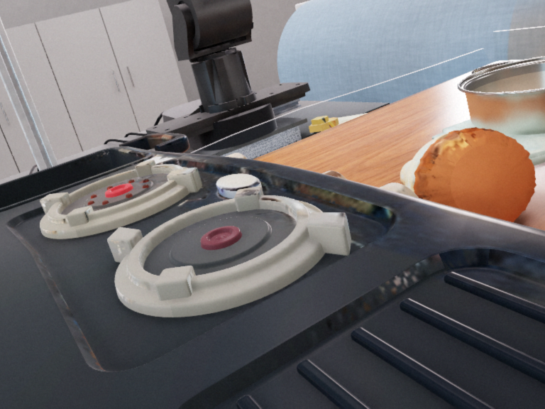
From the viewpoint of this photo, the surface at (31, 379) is 13.3 cm away.
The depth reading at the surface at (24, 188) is 39.2 cm.
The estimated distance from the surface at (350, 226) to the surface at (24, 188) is 30.1 cm.
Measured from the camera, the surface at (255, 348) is 12.4 cm away.
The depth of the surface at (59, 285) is 19.5 cm.
